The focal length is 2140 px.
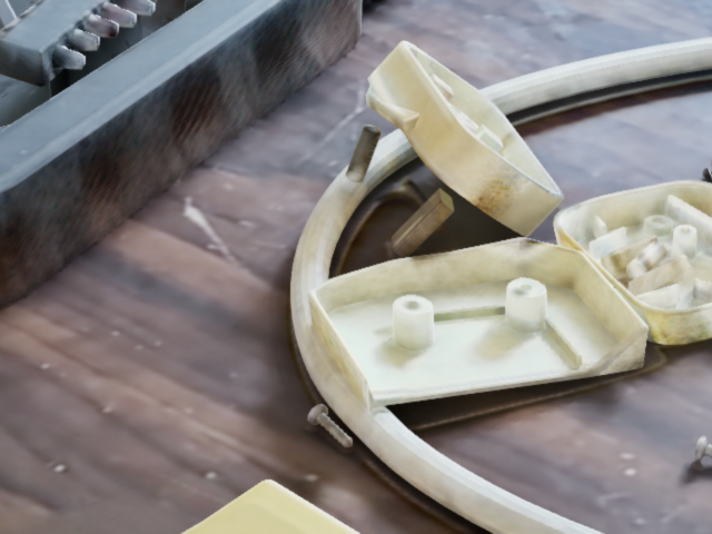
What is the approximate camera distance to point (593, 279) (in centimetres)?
46.4

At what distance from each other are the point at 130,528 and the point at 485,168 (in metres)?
0.117

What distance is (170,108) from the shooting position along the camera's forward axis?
0.509 m

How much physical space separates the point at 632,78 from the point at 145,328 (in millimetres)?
154

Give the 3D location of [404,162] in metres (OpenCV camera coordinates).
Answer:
(0.012, -0.025, 0.519)

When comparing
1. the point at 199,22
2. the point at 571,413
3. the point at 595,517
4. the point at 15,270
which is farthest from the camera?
the point at 199,22

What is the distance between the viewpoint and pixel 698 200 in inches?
19.46

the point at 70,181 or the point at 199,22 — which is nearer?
the point at 70,181

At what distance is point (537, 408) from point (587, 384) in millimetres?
14

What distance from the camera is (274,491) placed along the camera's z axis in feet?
1.244

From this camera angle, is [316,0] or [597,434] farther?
[316,0]

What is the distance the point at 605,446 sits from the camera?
1.415 feet

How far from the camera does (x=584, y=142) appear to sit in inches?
20.88

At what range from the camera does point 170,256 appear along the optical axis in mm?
495

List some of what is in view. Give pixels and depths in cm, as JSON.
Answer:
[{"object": "small screw", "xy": [708, 447], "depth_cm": 42.3}, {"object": "cream plug", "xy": [458, 149], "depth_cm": 46.9}]

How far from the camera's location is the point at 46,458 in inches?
17.12

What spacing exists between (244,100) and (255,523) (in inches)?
7.32

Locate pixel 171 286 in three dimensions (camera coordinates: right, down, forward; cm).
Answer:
(-4.2, 0.4, 48.5)
